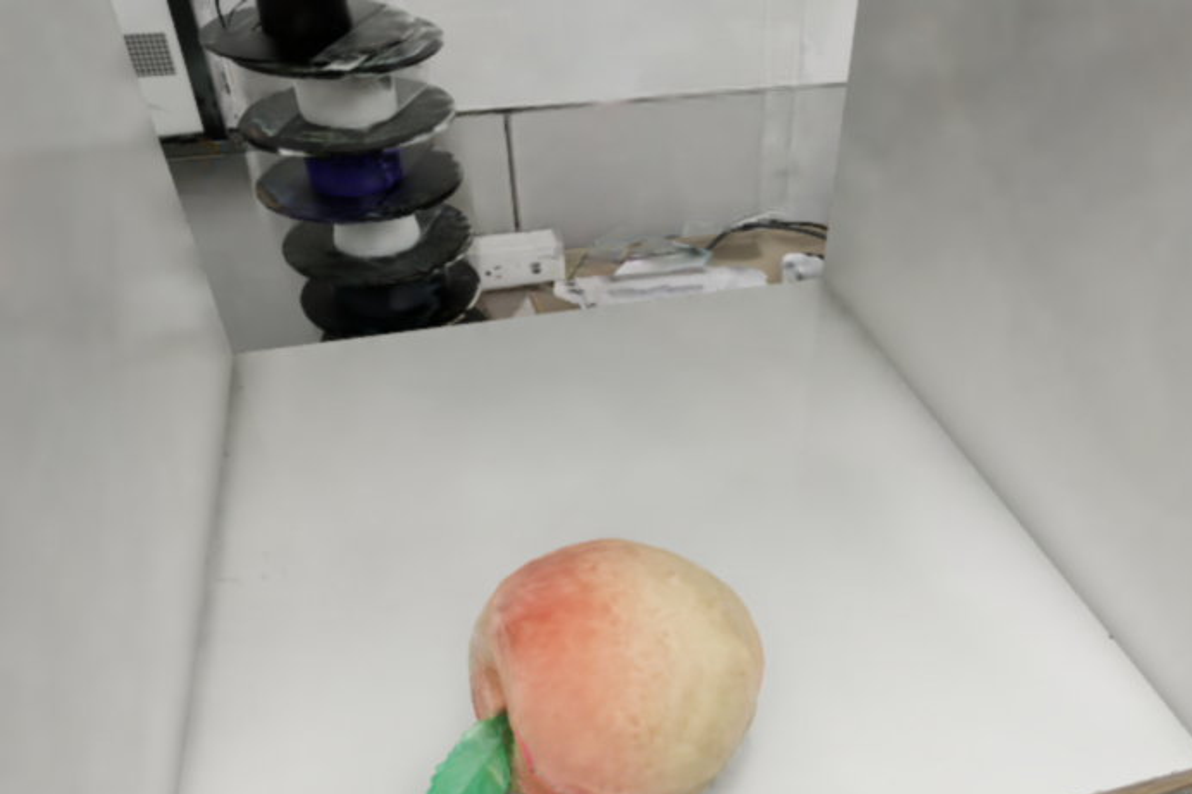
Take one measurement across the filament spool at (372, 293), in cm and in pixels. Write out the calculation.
True size ≈ 19.8 cm
Edges: (301, 306), (478, 275)
Size in pixels = sqrt((478 - 301)^2 + (306 - 275)^2) = 180 px
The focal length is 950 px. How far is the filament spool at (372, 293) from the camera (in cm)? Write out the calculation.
Distance from the camera = focal length * true size / size in pixels = 950 * 19.8 / 180 = 104.5 cm
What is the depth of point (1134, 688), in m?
0.293
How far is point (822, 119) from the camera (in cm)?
128.2
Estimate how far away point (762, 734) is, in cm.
28.0
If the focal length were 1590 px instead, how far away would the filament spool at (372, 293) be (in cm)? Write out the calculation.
Distance from the camera = focal length * true size / size in pixels = 1590 * 19.8 / 180 = 174.9 cm
